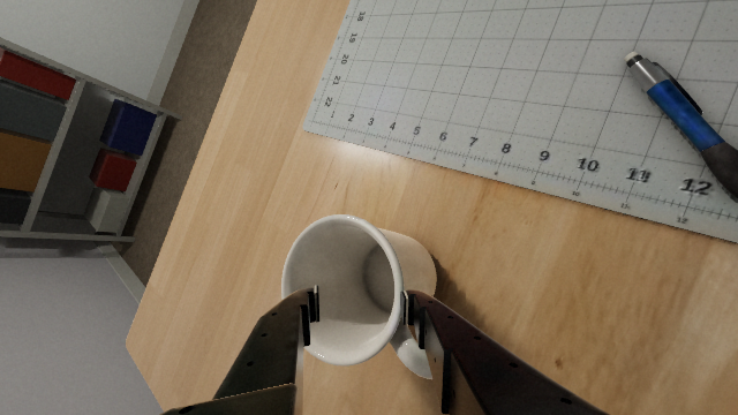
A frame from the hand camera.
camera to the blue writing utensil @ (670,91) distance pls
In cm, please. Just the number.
15.2
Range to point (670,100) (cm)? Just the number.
15.2
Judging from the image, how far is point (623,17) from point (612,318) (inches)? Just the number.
7.9
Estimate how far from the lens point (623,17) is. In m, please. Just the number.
0.178
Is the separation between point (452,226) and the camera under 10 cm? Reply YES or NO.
NO
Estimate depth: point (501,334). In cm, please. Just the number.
18.2
